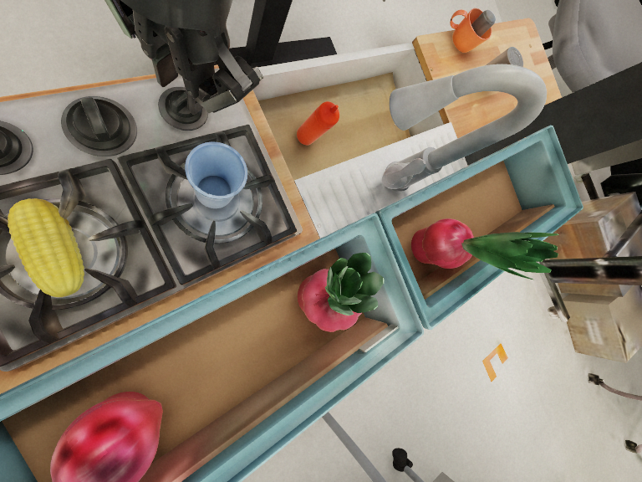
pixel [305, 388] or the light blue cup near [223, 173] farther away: the light blue cup near [223, 173]
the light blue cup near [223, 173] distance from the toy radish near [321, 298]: 7.2 inches
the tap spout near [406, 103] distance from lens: 10.0 inches
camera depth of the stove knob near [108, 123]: 10.3 inches
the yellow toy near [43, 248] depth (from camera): 8.3 inches
